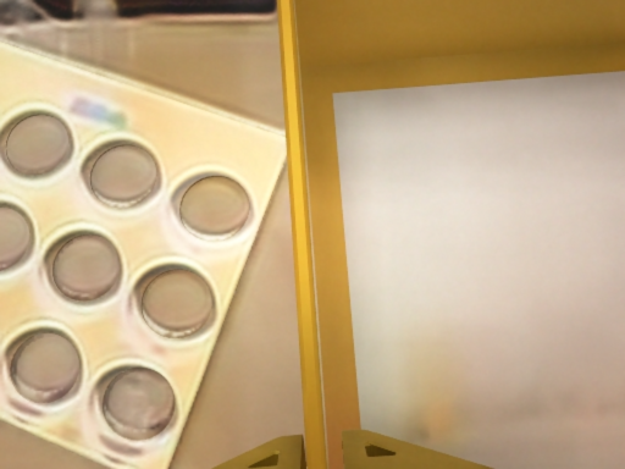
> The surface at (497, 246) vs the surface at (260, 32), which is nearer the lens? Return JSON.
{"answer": "surface at (497, 246)"}
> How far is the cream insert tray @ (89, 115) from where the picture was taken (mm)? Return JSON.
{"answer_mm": 267}
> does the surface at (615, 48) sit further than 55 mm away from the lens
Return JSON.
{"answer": true}
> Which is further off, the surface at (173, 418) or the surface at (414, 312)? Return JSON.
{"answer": "surface at (173, 418)"}
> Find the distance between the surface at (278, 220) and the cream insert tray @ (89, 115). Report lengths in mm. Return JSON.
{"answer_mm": 123}
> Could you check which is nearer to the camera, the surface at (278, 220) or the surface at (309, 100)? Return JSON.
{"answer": "surface at (309, 100)"}
